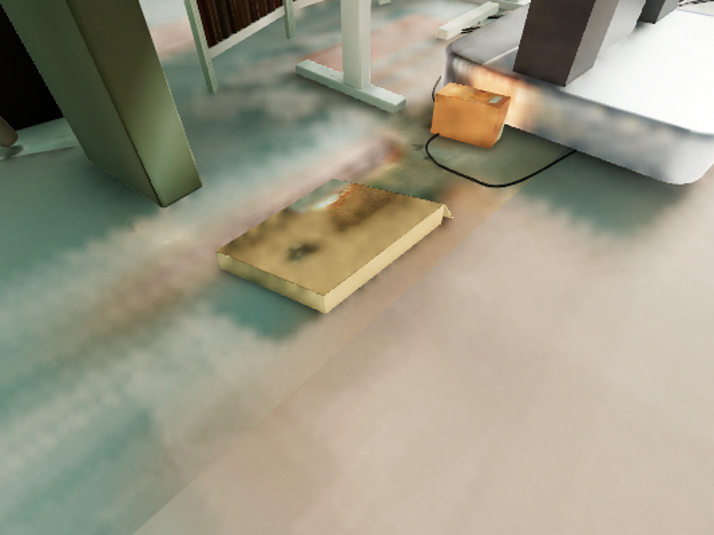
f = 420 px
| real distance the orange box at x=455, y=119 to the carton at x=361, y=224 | 18.9 inches |
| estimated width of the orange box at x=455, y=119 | 7.4 inches |
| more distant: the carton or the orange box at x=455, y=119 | the orange box |
